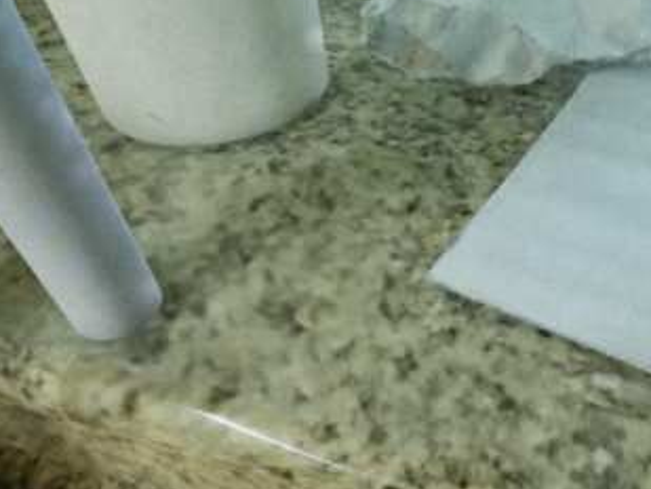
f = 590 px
Distance from camera to the spot at pixel [289, 157] minus distance to the spot at pixel [576, 211]: what is it (cm)? Format: JSON
Answer:
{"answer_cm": 7.5}
Along the viewing direction, how far away is the spot at pixel [510, 342] (cm)? Format: JSON
Answer:
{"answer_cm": 21.9}
Measure the spot at pixel [304, 458] to the spot at pixel [483, 454], straight line. (Unit: cm) Format: JSON
Answer:
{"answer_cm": 6.3}
distance camera the spot at pixel [310, 321]
(Unit: cm) Format: JSON
Answer:
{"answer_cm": 24.5}
